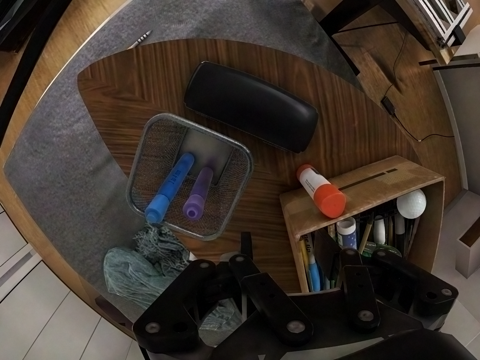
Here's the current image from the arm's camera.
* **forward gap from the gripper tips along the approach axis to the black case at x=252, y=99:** 0.10m
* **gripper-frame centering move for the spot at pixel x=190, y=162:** left 0.09m, up 0.05m
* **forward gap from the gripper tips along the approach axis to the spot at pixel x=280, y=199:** 0.14m
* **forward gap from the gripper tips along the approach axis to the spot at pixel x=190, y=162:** 0.12m
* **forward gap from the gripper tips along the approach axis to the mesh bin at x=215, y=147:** 0.14m
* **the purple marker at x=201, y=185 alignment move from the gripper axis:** left 0.07m, up 0.03m
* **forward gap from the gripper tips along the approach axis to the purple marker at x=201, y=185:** 0.08m
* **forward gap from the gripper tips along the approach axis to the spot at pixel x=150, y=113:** 0.13m
